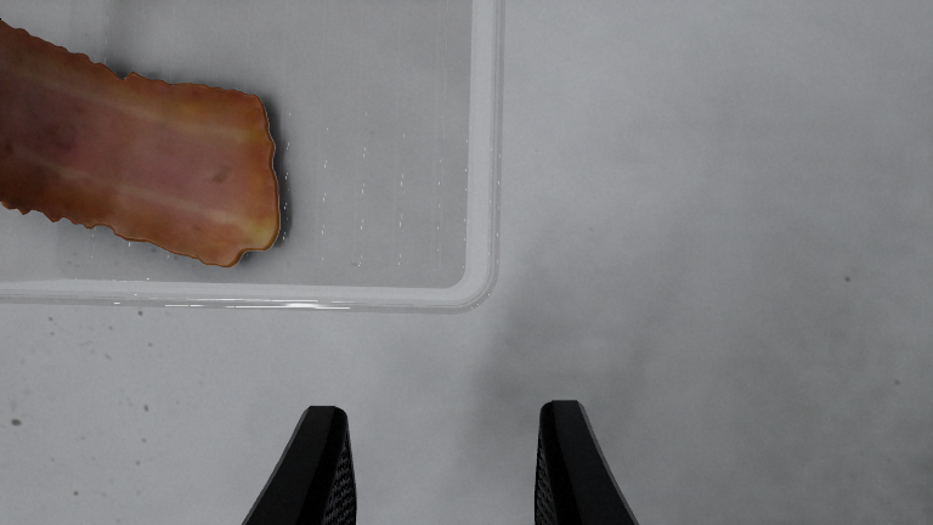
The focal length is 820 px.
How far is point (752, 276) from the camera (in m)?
0.23
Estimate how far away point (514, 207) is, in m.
0.24
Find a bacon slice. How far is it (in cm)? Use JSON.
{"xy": [146, 154], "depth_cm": 23.2}
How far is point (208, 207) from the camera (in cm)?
23.0
